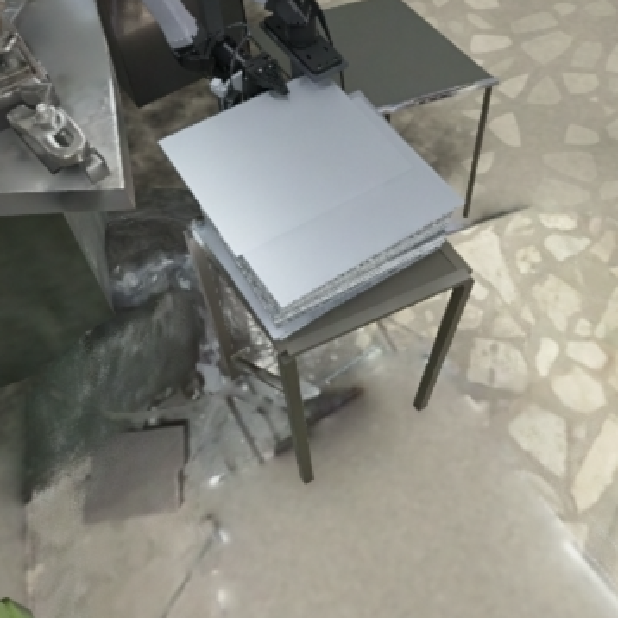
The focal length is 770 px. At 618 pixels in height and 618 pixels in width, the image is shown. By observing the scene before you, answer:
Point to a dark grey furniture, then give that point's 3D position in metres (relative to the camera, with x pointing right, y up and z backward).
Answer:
(387, 49), at (0.203, 0.666, -1.946)

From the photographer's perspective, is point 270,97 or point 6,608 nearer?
point 6,608

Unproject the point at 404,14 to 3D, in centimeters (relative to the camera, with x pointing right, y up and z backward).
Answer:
(25.6, 78.2, -201.3)

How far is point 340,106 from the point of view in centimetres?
150.0

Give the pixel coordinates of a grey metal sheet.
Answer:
[258, 195]

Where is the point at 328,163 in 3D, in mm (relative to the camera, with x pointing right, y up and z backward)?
(39, 274, -1424)

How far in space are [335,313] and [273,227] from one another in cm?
21.2

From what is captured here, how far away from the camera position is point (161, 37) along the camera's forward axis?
98.53 inches

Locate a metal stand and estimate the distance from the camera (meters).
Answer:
(370, 304), 1.455 meters

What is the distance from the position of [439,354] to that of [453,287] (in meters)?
0.299

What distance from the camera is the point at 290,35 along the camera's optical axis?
1495 mm

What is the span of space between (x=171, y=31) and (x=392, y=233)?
631 millimetres

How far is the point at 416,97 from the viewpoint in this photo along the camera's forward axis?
72.41 inches

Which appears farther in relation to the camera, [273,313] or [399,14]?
[399,14]

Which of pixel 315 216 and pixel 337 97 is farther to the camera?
pixel 337 97

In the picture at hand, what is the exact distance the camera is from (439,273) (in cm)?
148.3

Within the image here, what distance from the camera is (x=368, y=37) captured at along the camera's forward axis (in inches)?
77.72

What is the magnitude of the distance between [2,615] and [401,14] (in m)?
1.682

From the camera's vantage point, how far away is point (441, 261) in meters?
1.498

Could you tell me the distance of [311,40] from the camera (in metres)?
1.505
